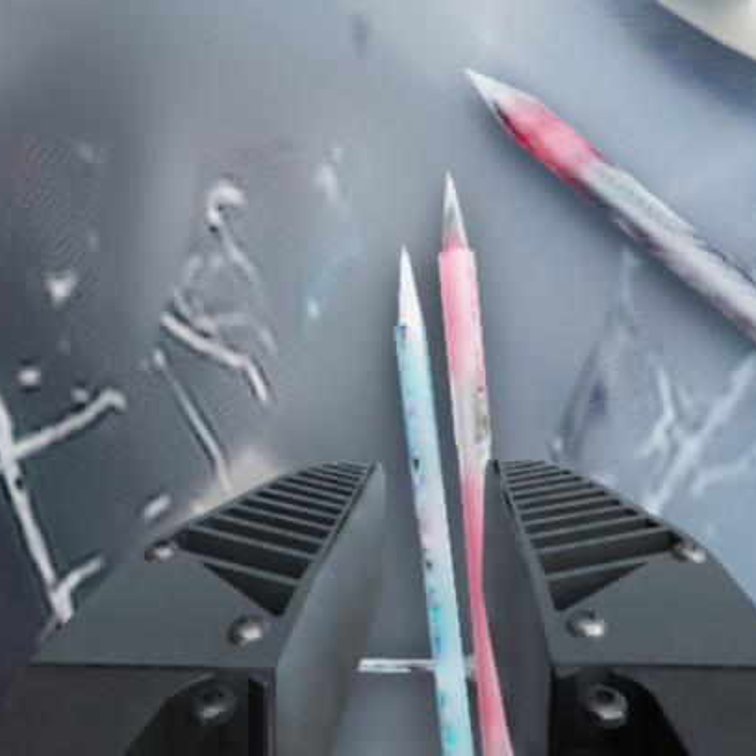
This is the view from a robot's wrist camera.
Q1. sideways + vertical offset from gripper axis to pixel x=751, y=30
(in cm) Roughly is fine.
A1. right: 7; up: 10

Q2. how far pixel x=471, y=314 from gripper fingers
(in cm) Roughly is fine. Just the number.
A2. 5

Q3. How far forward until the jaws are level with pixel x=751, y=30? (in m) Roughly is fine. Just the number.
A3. 0.03

